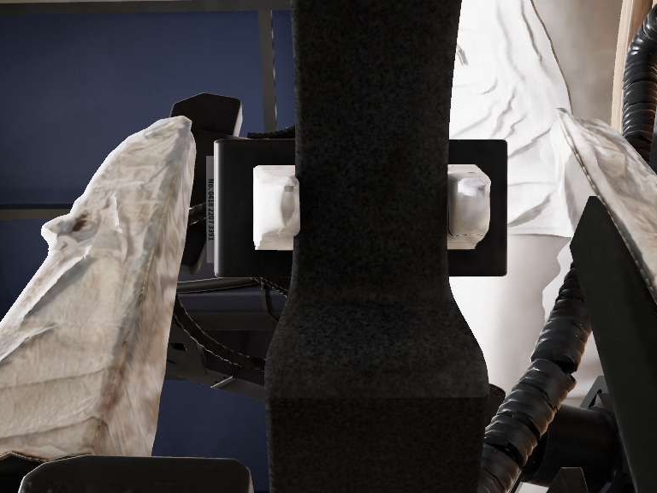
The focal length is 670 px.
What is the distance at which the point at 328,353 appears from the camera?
0.15 m

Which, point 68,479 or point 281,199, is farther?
point 281,199

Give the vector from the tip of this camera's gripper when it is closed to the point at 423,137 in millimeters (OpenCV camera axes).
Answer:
(13, -2, 25)

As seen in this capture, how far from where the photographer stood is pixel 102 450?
2.78 inches

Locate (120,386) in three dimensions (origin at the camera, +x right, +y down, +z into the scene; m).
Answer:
(-0.024, 0.016, 0.076)

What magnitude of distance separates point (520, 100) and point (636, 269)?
584mm

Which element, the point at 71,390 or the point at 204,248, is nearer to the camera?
the point at 71,390

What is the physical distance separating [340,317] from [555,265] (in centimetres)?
63.2

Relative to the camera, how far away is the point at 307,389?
0.14m

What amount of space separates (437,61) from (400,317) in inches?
2.29

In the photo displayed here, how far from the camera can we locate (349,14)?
0.457ft

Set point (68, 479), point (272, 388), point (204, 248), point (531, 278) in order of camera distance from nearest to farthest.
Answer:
1. point (68, 479)
2. point (272, 388)
3. point (204, 248)
4. point (531, 278)

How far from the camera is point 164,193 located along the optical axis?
0.10 m

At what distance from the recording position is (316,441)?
147 mm

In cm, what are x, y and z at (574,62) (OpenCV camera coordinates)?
(23.2, -17.4, 63.8)

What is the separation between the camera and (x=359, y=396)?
14.2 cm

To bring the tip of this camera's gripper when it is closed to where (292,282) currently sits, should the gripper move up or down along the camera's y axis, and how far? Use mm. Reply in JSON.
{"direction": "down", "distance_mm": 32}

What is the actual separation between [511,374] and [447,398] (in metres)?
0.70

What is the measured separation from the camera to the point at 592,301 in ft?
0.33

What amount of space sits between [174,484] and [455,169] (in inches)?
5.20

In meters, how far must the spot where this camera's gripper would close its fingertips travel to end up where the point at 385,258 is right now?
0.04

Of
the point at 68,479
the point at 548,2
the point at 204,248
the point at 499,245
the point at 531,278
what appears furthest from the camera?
the point at 531,278

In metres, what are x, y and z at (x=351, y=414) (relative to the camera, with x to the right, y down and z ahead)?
(0.005, 0.036, 0.144)

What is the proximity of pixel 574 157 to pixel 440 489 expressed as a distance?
8.2cm

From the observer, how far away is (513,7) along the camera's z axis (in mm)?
588

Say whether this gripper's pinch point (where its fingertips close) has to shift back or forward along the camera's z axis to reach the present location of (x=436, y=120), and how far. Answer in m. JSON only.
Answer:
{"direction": "forward", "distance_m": 0.024}

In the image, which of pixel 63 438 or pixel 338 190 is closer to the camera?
pixel 63 438
